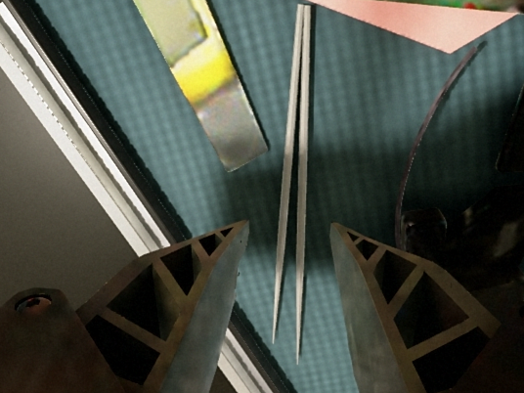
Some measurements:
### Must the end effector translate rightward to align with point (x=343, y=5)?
yes

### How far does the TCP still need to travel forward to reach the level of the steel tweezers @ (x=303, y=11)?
about 1.4 cm

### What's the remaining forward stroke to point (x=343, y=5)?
about 1.5 cm

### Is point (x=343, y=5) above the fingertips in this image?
yes

